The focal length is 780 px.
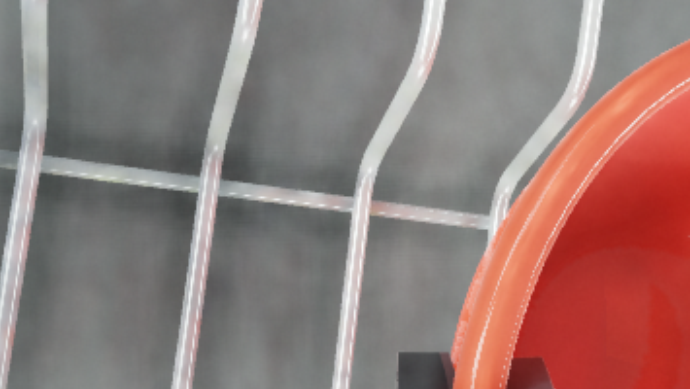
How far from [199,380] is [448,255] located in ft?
0.20

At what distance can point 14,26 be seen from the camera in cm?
15.9

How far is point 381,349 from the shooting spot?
18.1cm

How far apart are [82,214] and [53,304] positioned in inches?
0.73

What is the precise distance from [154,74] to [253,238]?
0.04 meters

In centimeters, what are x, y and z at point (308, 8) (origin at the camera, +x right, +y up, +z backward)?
(-0.8, 4.1, -17.4)

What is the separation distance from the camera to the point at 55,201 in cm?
16.2

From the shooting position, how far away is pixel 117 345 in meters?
0.17

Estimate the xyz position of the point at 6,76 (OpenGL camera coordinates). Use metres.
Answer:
(-0.065, 0.023, -0.159)

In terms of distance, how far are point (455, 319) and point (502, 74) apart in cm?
6.0

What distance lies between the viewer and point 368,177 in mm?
155

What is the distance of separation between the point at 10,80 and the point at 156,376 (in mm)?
66

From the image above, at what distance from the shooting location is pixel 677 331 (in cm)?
15.1

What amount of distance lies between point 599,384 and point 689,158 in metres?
0.05

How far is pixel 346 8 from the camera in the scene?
6.92 inches

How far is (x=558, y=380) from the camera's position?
0.14 m

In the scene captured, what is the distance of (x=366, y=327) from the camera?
0.18 meters

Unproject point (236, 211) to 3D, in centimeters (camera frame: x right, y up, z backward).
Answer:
(-2.3, -0.4, -17.1)
